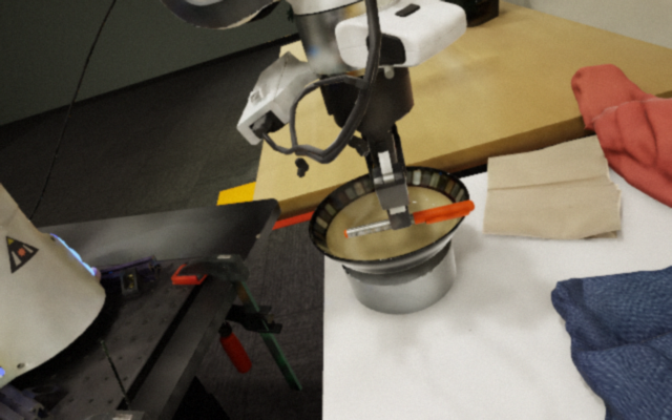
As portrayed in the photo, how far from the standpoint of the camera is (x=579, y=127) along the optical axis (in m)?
0.767

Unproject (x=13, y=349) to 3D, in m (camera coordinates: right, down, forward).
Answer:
(-0.331, 0.143, 0.448)

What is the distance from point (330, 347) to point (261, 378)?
982mm

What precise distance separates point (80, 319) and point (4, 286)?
0.273ft

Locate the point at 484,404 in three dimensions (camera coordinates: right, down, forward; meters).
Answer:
(0.143, 0.188, 0.421)

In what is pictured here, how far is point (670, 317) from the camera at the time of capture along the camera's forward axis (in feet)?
1.311

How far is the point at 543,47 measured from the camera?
107.2cm

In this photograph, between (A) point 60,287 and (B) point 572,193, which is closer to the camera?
(A) point 60,287

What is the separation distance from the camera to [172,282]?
563 millimetres

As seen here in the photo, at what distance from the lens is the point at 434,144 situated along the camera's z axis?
2.687 ft

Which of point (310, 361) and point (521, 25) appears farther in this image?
point (310, 361)

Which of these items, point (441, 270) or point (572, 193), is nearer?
point (441, 270)

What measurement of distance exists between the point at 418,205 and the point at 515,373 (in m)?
0.247

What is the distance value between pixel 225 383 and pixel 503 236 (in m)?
1.149

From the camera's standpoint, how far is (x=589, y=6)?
1.243m

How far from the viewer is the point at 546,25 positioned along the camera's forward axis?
1203mm

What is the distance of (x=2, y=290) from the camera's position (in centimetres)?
43.4
